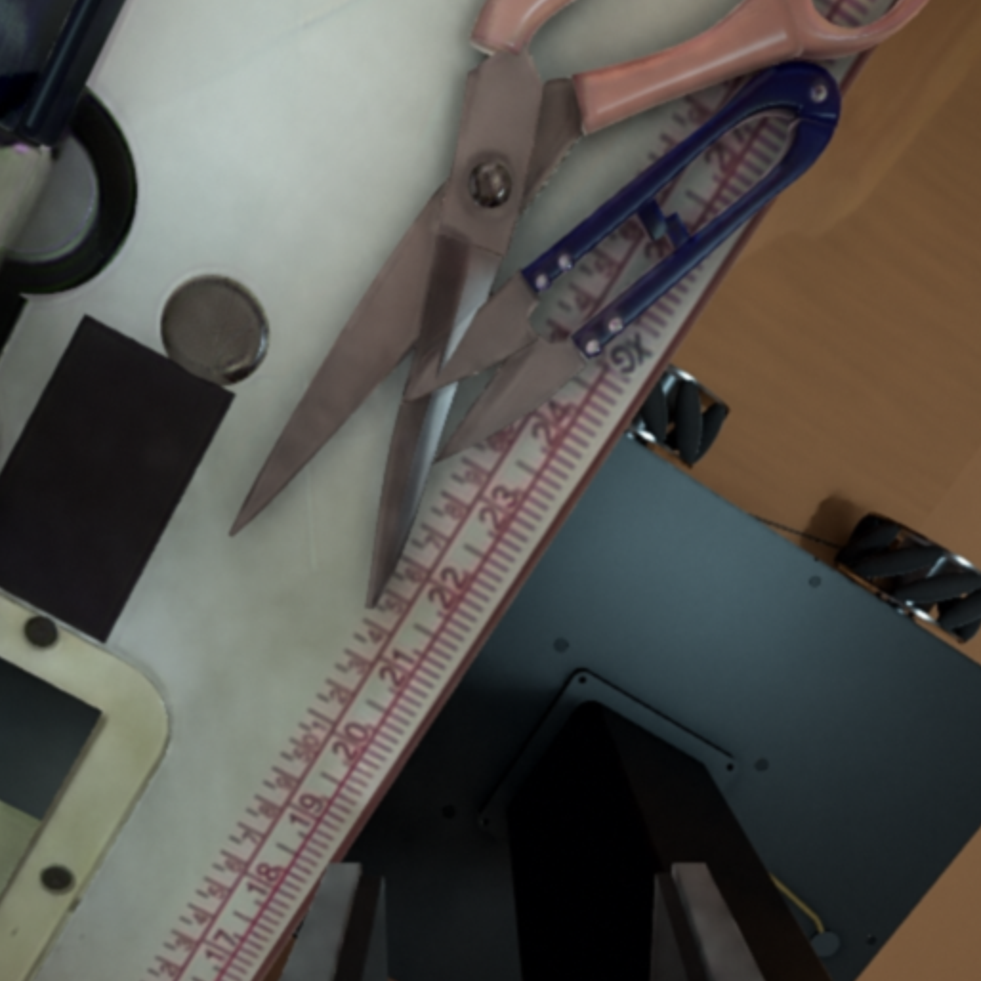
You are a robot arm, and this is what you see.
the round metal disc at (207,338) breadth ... 26mm
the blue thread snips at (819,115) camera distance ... 197mm
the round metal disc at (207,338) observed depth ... 210mm
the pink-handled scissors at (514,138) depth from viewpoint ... 196mm
